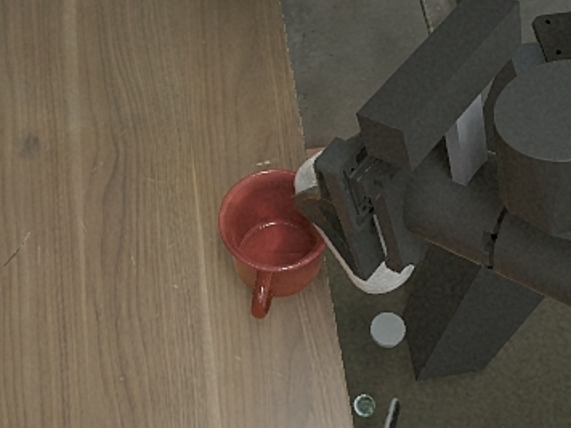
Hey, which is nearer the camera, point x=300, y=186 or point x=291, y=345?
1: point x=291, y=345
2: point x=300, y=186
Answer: 2
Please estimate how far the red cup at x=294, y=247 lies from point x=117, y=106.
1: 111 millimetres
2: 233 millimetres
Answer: 2
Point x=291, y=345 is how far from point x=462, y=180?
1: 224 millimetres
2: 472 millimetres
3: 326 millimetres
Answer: 3
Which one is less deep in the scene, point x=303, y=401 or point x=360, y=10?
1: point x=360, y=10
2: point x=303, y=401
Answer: 2
